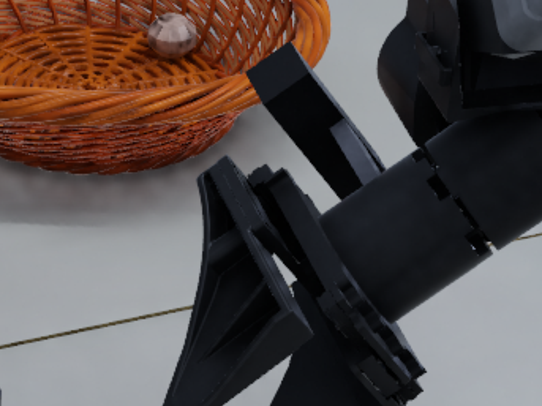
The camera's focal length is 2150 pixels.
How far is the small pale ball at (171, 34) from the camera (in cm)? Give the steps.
Real size ≈ 3.0 cm
Edges: (155, 52), (187, 19)
Size in pixels = √((187 − 155)² + (52 − 19)²) = 46 px
Depth = focal length × real size ÷ size in pixels = 2150 × 3.0 ÷ 46 = 140.2 cm
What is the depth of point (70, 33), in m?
1.43
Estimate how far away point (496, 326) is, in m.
1.21
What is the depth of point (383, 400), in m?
0.93
